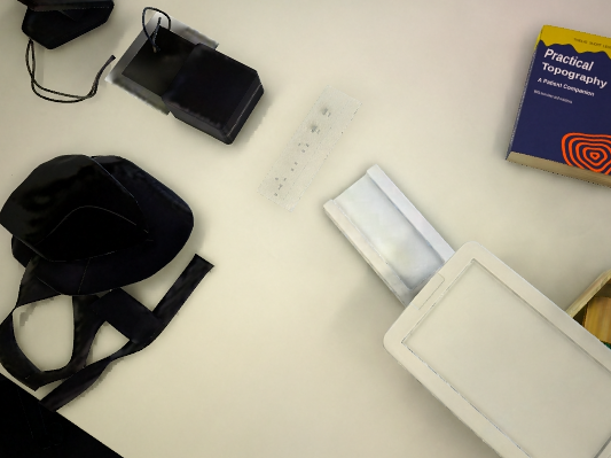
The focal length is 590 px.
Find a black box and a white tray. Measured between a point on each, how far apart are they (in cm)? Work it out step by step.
Black box: at (212, 86), depth ≈ 97.8 cm
White tray: at (373, 218), depth ≈ 96.6 cm
Gap across the image ≈ 34.5 cm
Depth gap = 97.8 − 96.6 = 1.2 cm
Distance = √(gap across the image² + depth gap²) = √(34.5² + 1.2²) = 34.5 cm
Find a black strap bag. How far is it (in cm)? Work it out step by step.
Location: (83, 214)
Opposite edges: (8, 198), (152, 343)
Apparent span = √((152 − 8)² + (343 − 198)²) = 204 px
Physical span ≈ 33.3 cm
Distance from the camera = focal length × physical span / apparent span = 590 × 33.3 / 204 = 96.3 cm
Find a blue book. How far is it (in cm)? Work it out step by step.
Location: (566, 98)
Opposite edges: (563, 175), (598, 35)
Apparent span = √((598 − 563)² + (175 − 35)²) = 144 px
Physical span ≈ 24.8 cm
Distance from the camera = focal length × physical span / apparent span = 590 × 24.8 / 144 = 101.6 cm
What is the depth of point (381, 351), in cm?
92.7
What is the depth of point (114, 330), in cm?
95.3
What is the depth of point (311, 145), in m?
1.016
